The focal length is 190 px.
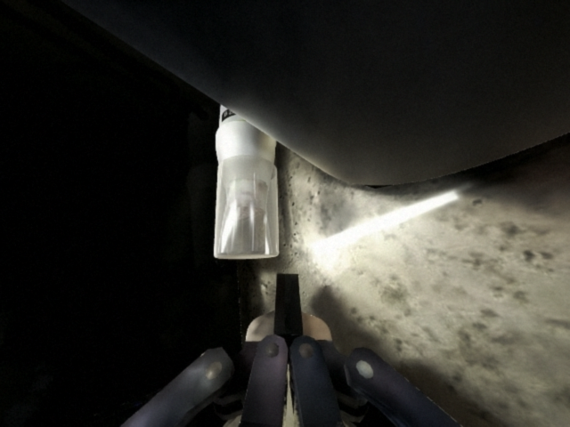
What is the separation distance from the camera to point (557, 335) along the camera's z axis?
6.1cm

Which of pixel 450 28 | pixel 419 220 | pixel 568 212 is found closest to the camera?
pixel 450 28

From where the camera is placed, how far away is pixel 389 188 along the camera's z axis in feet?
0.348

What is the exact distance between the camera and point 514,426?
0.064m

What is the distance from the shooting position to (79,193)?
110mm

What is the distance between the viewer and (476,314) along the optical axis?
0.244 ft

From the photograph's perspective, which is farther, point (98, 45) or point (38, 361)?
point (98, 45)

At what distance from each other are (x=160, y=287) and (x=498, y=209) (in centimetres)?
17.5

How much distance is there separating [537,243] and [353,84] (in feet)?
0.289

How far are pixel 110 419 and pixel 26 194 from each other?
0.116 m

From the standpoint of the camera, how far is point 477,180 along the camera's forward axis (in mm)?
81

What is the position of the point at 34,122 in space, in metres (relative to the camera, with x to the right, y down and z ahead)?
(-0.145, -0.053, 0.109)

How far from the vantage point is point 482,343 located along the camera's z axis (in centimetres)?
7.2

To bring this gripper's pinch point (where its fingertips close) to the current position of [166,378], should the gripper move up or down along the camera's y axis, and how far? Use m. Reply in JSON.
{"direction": "down", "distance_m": 0.048}

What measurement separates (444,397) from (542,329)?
0.044 meters

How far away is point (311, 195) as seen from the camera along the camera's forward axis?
0.147m

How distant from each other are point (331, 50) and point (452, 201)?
0.289 feet

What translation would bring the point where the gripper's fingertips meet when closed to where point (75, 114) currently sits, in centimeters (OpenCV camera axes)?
(-14.0, -10.8, 1.1)

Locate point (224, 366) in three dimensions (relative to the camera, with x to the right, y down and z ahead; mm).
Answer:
(-20, 51, 63)

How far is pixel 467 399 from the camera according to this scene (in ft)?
0.237

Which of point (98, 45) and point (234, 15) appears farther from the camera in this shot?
point (98, 45)

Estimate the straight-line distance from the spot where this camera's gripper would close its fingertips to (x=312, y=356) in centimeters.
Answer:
4.9

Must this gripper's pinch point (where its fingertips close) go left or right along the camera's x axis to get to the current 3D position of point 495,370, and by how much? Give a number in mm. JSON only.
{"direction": "right", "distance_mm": 75}

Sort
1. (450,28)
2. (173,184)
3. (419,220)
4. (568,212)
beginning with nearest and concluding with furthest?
(450,28)
(568,212)
(419,220)
(173,184)

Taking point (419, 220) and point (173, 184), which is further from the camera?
point (173, 184)

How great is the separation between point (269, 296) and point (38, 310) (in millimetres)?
127

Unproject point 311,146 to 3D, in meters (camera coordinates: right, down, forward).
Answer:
(0.010, -0.025, 0.071)
